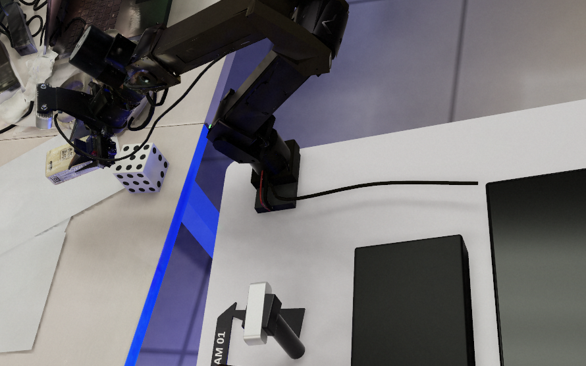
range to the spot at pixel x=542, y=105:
2.08 m
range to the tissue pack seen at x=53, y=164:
1.21 m
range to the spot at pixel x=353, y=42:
2.46 m
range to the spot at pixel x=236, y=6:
0.93 m
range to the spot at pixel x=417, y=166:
1.16 m
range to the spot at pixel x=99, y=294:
1.23 m
